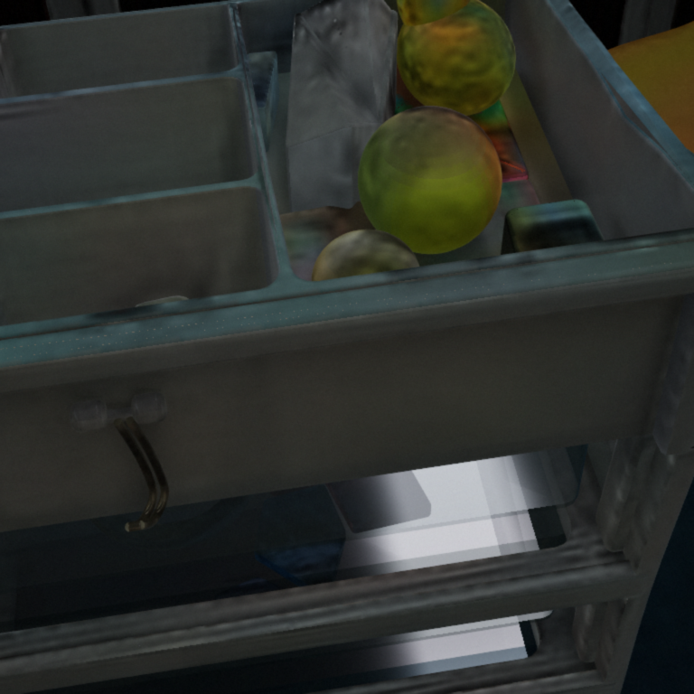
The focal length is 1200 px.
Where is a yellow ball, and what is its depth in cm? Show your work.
Position in the image: (406, 173)
Endpoints: (368, 141), (493, 215)
Apparent span = √((493 - 368)² + (215 - 141)²) = 145 px
Actual span ≈ 3.3 cm
Depth = focal length · actual span / apparent span = 1200 · 3.3 / 145 = 27.3 cm
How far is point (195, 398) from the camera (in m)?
0.232
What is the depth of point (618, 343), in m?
0.239
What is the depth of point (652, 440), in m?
0.271
